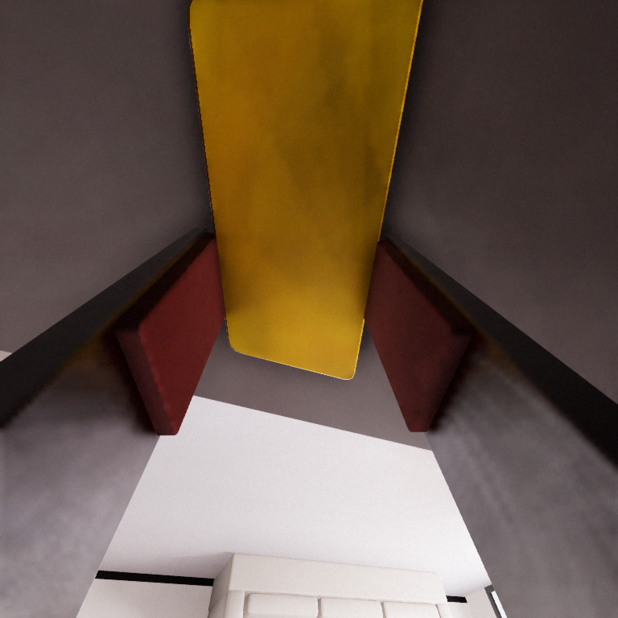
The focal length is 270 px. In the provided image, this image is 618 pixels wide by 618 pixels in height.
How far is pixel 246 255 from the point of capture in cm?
6.9

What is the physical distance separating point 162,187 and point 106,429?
2.47 inches

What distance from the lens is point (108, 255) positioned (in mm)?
80

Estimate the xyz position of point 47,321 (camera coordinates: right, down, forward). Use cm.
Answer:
(-9.0, 0.4, 9.1)

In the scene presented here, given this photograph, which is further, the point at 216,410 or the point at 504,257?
the point at 216,410

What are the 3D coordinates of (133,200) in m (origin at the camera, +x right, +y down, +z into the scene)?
(-0.048, -0.030, 0.073)

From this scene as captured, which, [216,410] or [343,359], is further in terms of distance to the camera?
[216,410]

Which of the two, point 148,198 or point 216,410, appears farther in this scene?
point 216,410

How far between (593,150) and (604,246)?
0.033 meters

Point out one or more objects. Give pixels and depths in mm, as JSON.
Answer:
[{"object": "yellow flat scraper", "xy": [292, 299], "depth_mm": 76}]

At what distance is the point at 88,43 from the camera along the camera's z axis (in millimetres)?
56

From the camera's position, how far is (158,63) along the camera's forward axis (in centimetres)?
5.8

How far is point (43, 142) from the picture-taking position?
65 millimetres

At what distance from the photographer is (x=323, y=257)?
7.0 cm

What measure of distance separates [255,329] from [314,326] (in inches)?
0.70

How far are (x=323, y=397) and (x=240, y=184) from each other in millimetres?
91

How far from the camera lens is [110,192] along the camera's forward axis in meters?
0.071

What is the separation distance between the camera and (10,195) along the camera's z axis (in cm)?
7.1
